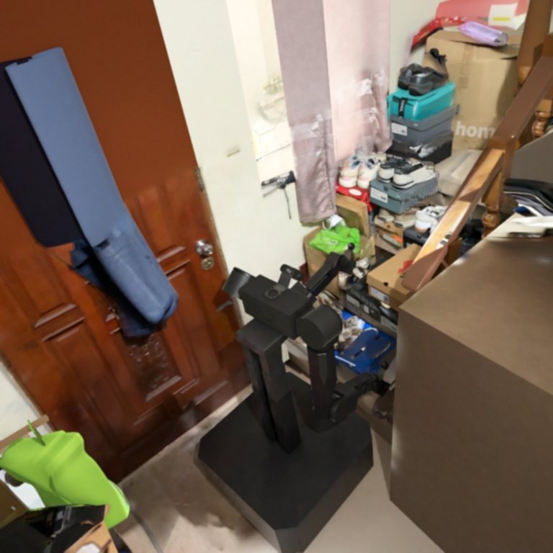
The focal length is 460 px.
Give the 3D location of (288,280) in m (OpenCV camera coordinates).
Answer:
(0.043, 0.014, 1.638)

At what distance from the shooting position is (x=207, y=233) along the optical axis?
6.602ft

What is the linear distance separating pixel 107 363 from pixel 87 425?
30.9 cm

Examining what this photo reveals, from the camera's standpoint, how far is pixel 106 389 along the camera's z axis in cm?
199.5

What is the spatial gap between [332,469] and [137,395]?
93.8 cm

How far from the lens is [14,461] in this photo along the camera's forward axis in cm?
108.1

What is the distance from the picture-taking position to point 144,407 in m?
2.176

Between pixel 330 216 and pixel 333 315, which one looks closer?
pixel 333 315

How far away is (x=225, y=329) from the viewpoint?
2.313 meters

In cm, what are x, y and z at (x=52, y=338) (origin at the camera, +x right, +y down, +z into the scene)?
(-85.4, 23.4, 174.2)

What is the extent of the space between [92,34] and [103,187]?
1.539ft

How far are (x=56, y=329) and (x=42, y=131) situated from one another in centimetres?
77.8

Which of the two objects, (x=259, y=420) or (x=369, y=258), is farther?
(x=369, y=258)

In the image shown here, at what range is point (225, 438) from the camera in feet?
6.821

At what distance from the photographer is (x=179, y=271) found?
1997 mm

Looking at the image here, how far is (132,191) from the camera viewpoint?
171.5 cm

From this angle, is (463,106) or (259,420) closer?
(259,420)
